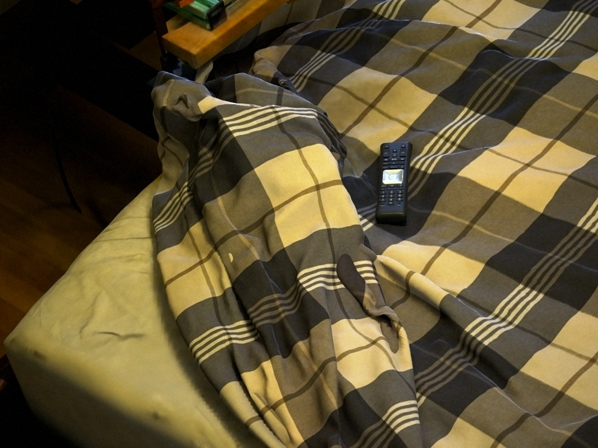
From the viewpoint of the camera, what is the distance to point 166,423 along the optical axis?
107.71 inches

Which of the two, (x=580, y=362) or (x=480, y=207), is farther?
(x=480, y=207)

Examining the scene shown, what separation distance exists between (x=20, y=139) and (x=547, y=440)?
2.01m

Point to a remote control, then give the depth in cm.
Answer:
[394,154], 303.6 cm

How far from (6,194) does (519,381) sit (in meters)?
1.76

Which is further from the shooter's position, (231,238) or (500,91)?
(500,91)

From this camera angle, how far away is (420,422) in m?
2.61

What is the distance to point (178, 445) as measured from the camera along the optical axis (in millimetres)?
2727

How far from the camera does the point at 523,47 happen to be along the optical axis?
3.19 metres

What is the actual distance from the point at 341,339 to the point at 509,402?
263 millimetres

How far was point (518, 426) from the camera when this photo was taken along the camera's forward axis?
256.7 centimetres

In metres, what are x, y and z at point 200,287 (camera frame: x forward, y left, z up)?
(2.820, 0.147, -0.095)

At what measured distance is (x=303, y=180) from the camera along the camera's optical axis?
2846 mm

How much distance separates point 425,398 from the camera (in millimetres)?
2627

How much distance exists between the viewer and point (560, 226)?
9.444ft

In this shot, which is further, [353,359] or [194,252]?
[194,252]

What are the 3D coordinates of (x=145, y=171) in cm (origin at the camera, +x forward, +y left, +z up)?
(409.2, 33.1, 11.3)

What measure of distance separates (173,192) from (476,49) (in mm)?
595
